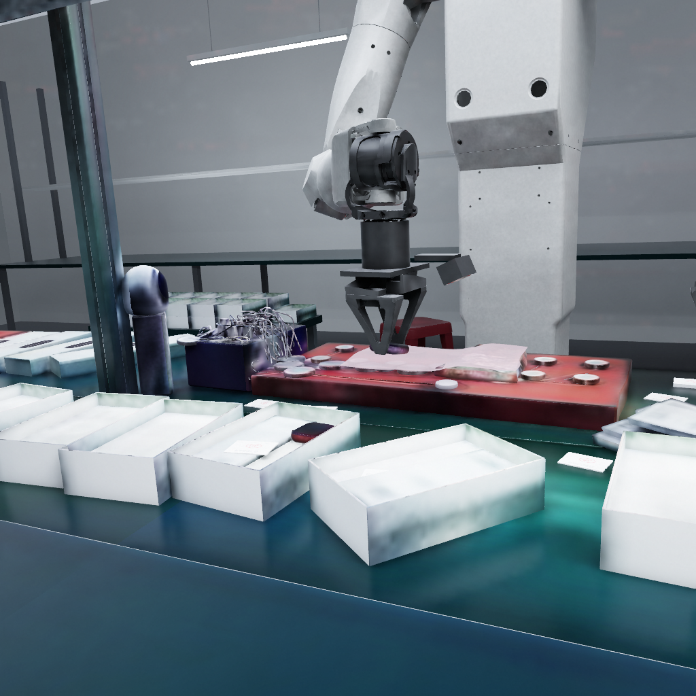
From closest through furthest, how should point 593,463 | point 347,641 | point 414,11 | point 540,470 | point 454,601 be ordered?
point 347,641 < point 454,601 < point 540,470 < point 593,463 < point 414,11

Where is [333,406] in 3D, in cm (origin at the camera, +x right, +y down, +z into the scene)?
(-2.0, 8.2, 87.9)

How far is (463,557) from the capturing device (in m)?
0.488

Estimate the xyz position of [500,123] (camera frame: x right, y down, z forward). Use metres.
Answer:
(0.247, -0.363, 1.016)

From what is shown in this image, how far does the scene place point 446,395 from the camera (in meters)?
0.820

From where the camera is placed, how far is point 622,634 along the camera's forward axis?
393 mm

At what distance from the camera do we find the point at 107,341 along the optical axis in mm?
951

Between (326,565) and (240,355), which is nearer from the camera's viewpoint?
(326,565)

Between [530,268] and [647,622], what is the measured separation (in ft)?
2.519

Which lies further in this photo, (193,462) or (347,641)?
(193,462)

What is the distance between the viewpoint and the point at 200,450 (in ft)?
2.116

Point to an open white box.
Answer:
[147,470]

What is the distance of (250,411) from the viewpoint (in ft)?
2.894

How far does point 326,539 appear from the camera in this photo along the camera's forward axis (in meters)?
0.525

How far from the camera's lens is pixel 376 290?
0.712 meters

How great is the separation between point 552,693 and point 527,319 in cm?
82.8

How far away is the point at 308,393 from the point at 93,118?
1.644ft

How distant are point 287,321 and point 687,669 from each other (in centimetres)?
223.1
